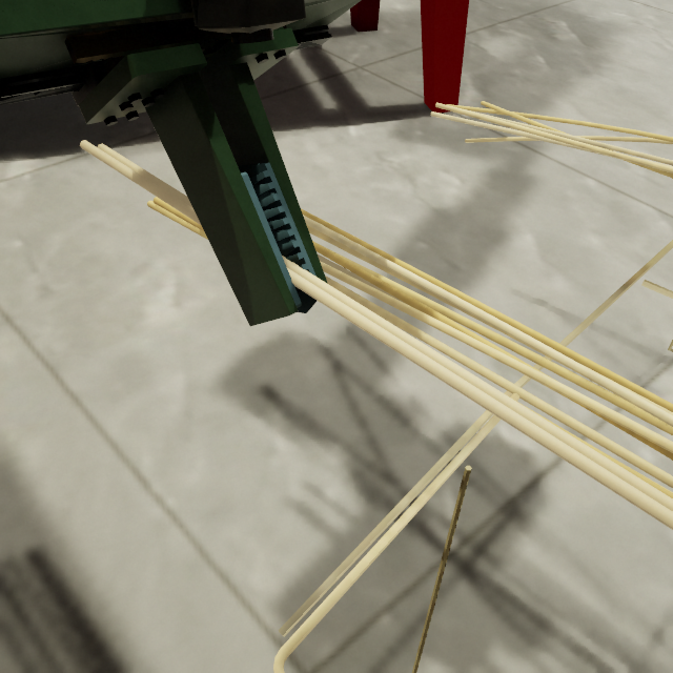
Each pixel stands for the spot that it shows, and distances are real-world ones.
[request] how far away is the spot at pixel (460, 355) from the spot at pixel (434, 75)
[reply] 59.9 cm
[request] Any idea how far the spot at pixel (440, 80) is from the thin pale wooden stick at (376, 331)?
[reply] 63.3 cm
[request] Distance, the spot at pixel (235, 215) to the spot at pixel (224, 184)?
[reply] 1.0 cm
